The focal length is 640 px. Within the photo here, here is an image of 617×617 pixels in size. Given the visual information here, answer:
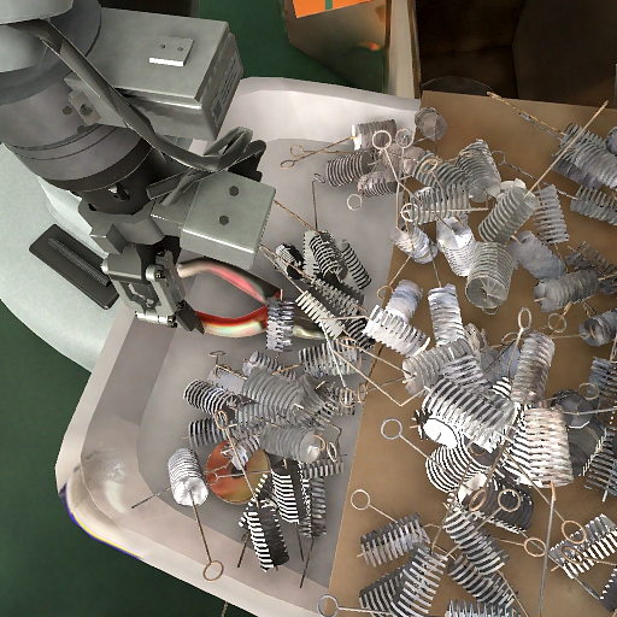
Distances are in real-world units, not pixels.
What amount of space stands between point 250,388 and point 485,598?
0.616 ft

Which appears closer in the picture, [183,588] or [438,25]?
[183,588]

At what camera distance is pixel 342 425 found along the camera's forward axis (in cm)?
46.7

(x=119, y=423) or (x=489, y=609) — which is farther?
(x=119, y=423)

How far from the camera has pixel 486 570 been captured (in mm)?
349

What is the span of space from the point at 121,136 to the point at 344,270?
0.671 feet

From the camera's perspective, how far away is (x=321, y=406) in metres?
0.44

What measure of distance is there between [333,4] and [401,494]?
0.98 metres

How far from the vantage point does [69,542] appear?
3.497ft

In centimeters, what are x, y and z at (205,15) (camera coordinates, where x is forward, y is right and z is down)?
(155.9, -25.3, -72.0)

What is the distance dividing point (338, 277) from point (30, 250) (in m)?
0.70

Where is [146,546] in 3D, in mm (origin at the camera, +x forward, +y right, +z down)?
(406, -104, 152)

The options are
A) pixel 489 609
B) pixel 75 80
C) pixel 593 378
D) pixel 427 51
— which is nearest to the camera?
pixel 75 80

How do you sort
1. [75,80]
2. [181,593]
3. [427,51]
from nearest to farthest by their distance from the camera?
[75,80]
[181,593]
[427,51]

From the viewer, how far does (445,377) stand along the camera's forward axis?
331mm

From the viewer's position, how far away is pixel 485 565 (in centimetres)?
34.6

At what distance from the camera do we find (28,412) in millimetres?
1167

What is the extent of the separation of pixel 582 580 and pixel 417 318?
18.9cm

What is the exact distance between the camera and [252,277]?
19.49 inches

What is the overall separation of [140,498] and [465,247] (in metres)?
0.28

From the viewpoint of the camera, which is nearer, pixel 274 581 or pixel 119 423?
pixel 274 581

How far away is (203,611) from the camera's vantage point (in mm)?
1007

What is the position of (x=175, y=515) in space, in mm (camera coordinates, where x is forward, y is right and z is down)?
(446, -93, 145)
